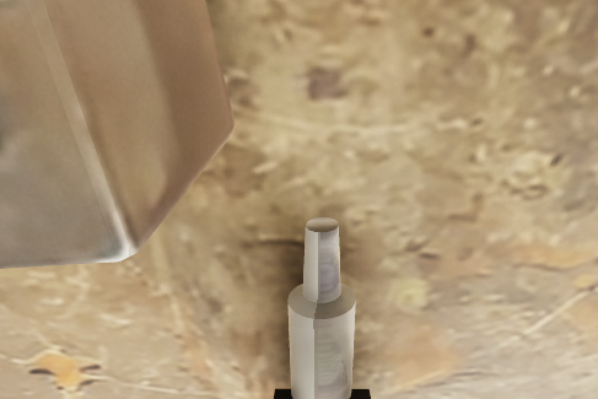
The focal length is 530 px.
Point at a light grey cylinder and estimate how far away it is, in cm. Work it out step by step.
Pixel: (308, 324)
Edges: (290, 359), (352, 359)
Size in the image = 352 - 290 = 62 px
Real size ~ 1.7 cm
Depth = focal length * real size / size in the image = 530 * 1.7 / 62 = 14.5 cm
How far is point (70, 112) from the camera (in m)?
0.063
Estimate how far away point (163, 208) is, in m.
0.081
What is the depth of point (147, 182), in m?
0.077
